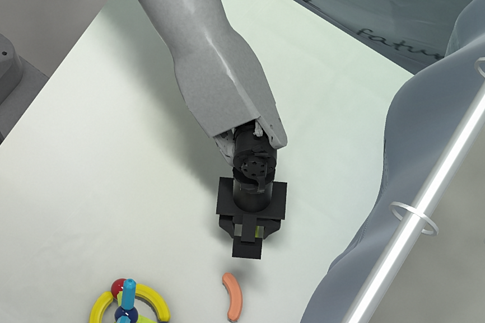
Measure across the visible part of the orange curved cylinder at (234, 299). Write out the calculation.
Actual size ~ 7.3 cm
Endpoints: (230, 272), (237, 320)
Size in the image = sqrt((237 - 230)**2 + (320 - 272)**2) = 49 px
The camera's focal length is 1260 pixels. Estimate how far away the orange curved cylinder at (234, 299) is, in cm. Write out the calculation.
Distance = focal length * actual size / size in the image = 1260 * 7.3 / 49 = 187.7 cm
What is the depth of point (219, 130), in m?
1.753
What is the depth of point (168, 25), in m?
1.708
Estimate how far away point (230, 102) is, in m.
1.723
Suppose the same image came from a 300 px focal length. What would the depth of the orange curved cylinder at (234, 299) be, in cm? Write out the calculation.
Distance = focal length * actual size / size in the image = 300 * 7.3 / 49 = 44.7 cm
